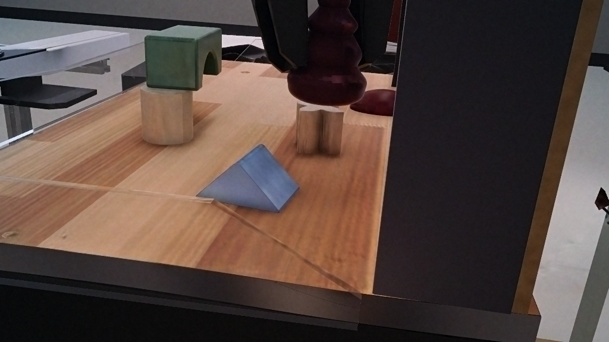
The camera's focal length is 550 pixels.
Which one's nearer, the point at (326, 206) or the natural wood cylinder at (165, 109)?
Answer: point at (326, 206)
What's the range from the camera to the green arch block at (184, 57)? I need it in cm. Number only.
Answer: 30.0
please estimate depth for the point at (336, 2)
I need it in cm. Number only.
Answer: 21.6
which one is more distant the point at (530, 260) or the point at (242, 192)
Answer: point at (242, 192)
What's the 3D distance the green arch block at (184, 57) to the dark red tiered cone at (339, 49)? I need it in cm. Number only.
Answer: 11.5
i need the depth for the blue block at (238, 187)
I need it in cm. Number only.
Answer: 23.8
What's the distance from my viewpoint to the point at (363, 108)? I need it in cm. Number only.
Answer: 40.0
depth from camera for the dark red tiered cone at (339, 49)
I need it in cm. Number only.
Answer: 21.7
